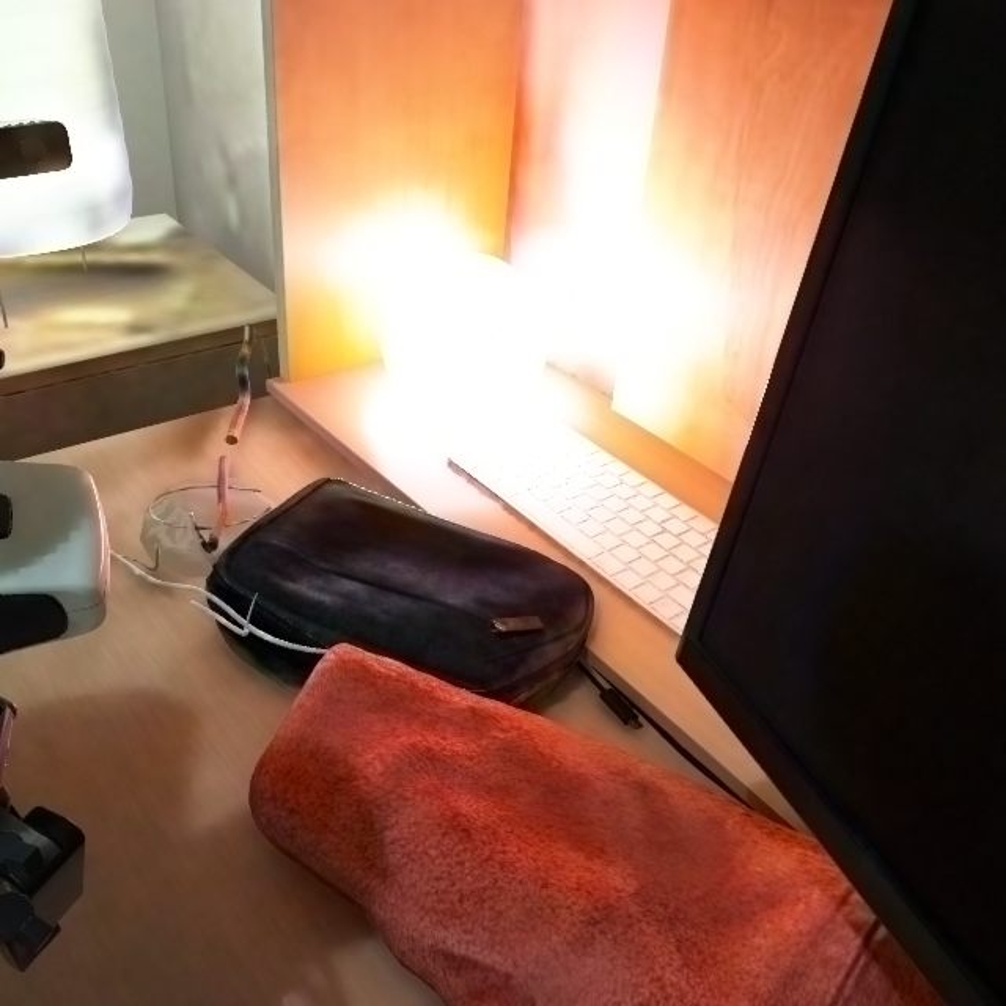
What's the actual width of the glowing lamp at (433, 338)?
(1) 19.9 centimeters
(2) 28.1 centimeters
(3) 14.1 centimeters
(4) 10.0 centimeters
(3)
